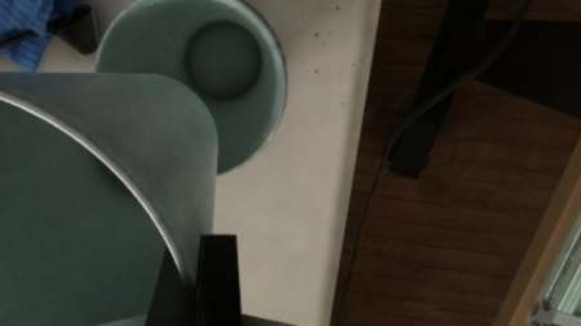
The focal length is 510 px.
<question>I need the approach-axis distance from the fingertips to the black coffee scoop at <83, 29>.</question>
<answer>Approximately 267 mm.</answer>
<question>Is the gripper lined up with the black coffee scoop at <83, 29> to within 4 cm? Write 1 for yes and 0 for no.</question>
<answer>0</answer>
